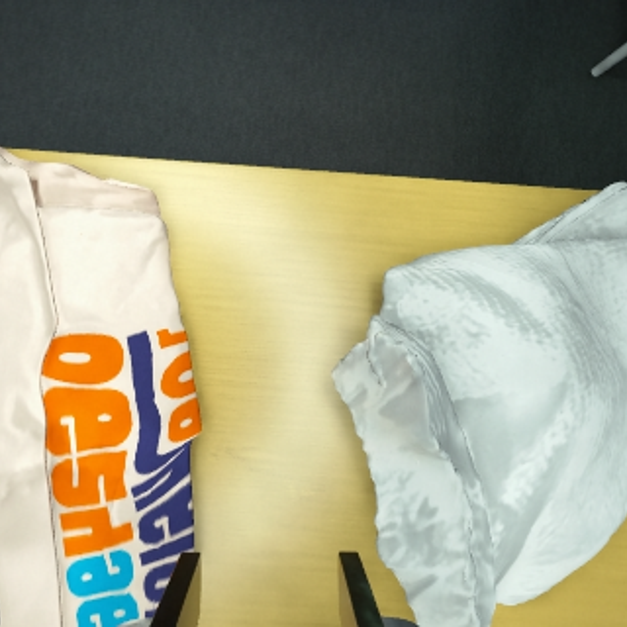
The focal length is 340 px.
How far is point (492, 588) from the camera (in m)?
0.182
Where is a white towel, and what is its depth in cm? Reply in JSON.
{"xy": [502, 410], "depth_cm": 19.2}
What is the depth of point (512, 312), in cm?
19.4
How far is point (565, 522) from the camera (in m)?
0.203
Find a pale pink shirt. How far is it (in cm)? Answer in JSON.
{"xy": [65, 484], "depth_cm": 22.1}
